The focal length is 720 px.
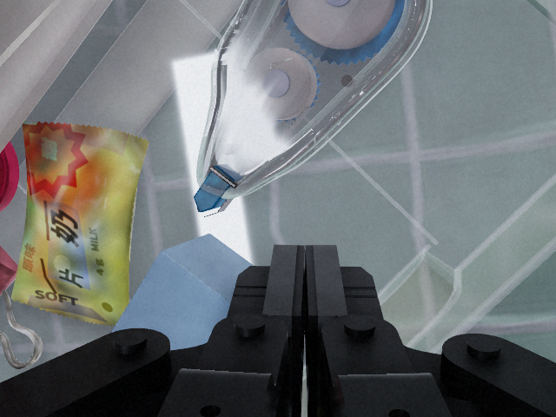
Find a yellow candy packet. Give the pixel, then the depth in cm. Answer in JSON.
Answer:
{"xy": [85, 247], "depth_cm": 19.9}

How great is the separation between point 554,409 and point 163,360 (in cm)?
5.5

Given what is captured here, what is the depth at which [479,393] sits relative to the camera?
10.1 centimetres

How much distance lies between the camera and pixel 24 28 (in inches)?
5.72

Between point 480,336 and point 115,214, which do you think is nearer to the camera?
point 480,336

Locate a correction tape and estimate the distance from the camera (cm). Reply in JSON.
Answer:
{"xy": [258, 109], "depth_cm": 18.2}

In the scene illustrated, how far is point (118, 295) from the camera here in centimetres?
20.5

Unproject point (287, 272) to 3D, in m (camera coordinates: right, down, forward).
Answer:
(0.002, 0.012, 0.139)

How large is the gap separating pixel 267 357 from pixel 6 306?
0.141 m

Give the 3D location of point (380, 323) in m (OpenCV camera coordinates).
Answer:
(0.017, 0.019, 0.116)

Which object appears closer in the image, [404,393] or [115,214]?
[404,393]

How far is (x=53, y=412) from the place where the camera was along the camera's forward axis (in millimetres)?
93

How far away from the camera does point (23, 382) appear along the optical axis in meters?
0.100

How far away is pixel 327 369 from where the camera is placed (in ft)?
0.349

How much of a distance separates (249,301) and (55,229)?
8.8cm

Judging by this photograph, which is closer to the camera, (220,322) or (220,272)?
(220,322)

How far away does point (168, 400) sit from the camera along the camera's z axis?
87 mm

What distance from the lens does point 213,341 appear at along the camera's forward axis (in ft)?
0.363

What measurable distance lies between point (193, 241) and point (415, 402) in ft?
0.362
